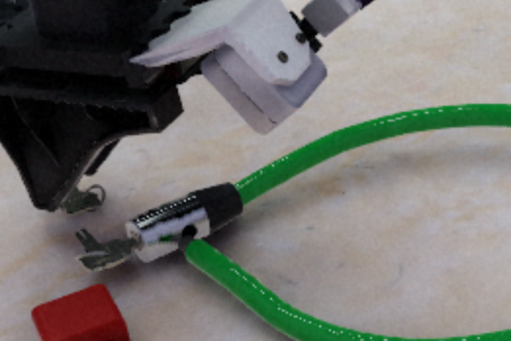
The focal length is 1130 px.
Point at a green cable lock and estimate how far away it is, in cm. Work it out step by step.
Pixel: (185, 212)
Opposite edges: (137, 241), (240, 195)
Span in pixels = √((240 − 137)² + (241 − 195)²) = 113 px
Physical span ≈ 5.5 cm
Distance from the camera = focal length × physical span / span in pixels = 1130 × 5.5 / 113 = 55.0 cm
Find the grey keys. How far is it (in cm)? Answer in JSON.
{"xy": [108, 257], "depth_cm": 52.3}
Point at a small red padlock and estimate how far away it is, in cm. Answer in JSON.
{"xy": [71, 326], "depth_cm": 46.9}
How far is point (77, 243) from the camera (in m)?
0.561
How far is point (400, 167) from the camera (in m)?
0.586
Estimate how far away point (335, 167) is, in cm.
59.4
